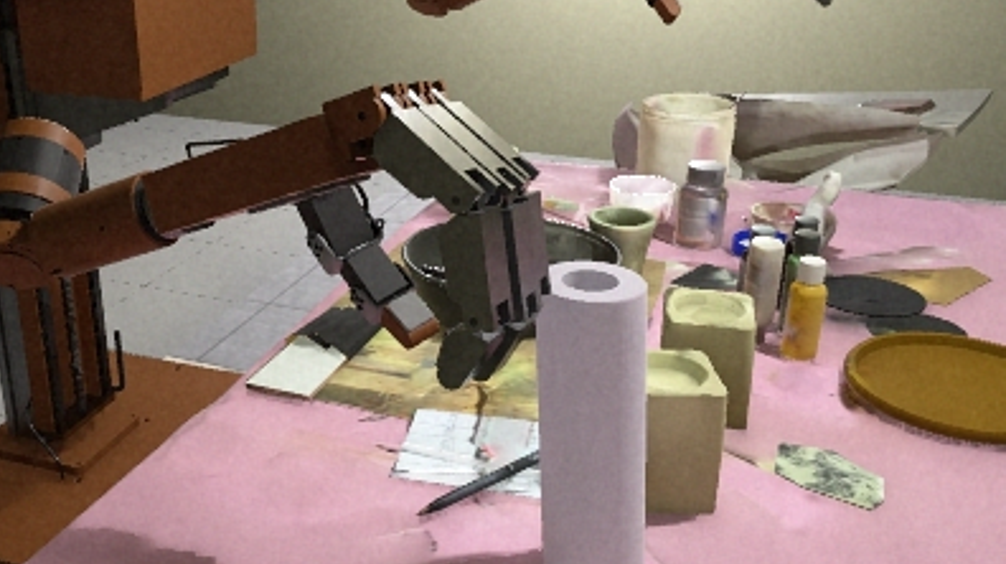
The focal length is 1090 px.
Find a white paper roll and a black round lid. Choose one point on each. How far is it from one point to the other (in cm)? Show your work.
White paper roll: pixel (600, 359), depth: about 67.2 cm
Black round lid: pixel (875, 303), depth: about 117.9 cm
Offset in the image plane: about 41.0 cm
Depth offset = 117.9 - 67.2 = 50.7 cm
Straight-line distance = sqrt(offset in the image plane^2 + depth offset^2) = sqrt(41.0^2 + 50.7^2) = 65.2 cm
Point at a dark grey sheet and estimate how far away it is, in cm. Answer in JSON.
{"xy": [349, 329], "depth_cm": 111.1}
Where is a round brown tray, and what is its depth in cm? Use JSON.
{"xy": [953, 372], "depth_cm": 102.6}
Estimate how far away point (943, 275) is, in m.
1.254
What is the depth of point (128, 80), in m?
1.244
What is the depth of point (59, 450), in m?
1.639
